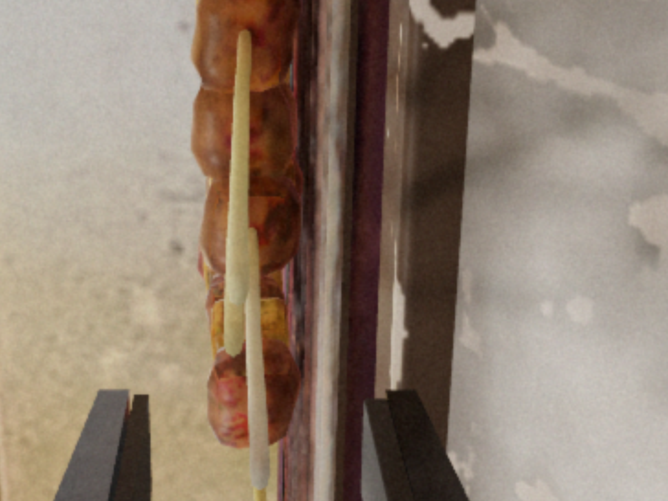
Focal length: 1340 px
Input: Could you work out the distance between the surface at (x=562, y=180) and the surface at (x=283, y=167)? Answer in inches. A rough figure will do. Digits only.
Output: 3
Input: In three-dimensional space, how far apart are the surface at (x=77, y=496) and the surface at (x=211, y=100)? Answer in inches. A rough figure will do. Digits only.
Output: 5
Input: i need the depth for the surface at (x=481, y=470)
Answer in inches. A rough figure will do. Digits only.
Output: 9
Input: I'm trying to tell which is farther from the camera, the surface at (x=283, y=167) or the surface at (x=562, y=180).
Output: surface at (x=283, y=167)
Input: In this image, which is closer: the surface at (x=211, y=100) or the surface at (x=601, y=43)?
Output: surface at (x=601, y=43)
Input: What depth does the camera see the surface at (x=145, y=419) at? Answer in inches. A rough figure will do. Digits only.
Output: 7
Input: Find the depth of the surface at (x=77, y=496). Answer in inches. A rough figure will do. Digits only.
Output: 6
